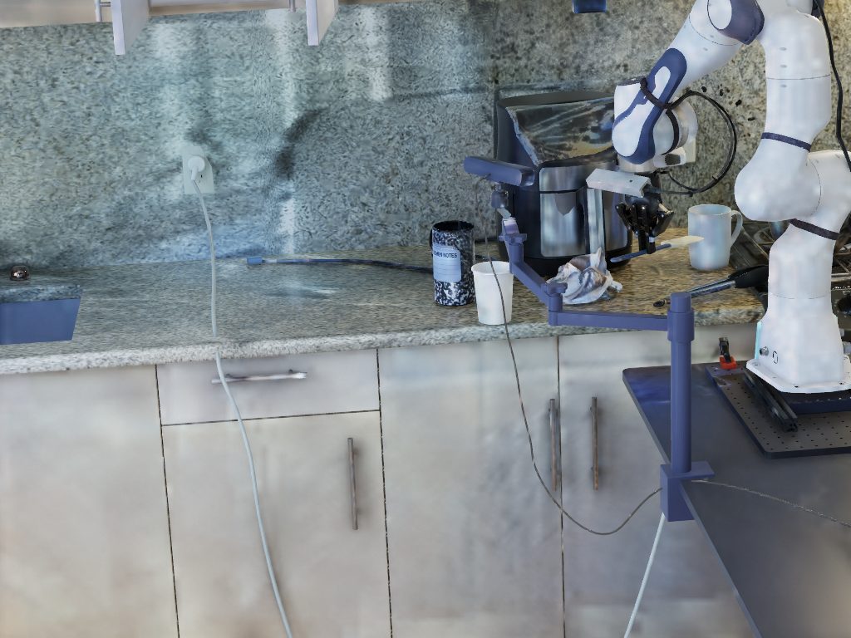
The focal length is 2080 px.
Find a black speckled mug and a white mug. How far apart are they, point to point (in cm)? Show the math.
Black speckled mug: at (459, 281), depth ≈ 418.8 cm
White mug: at (719, 237), depth ≈ 434.0 cm
Offset in the image plane ≈ 55.5 cm
Depth offset = 434.0 − 418.8 = 15.2 cm
Total distance = √(offset in the image plane² + depth offset²) = √(55.5² + 15.2²) = 57.5 cm
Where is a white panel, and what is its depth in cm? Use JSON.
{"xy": [327, 8], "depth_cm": 395.3}
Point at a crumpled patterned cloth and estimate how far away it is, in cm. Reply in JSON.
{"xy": [597, 278], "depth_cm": 416.6}
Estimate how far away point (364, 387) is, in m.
4.131
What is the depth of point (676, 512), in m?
3.425
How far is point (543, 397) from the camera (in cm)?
417.2
